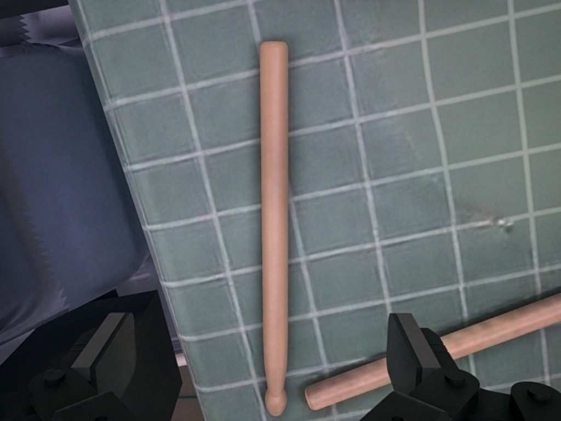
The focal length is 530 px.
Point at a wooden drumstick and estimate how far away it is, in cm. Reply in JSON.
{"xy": [268, 52], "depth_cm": 29.1}
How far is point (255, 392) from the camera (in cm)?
36.0
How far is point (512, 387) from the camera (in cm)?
13.1
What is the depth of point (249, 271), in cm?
33.9
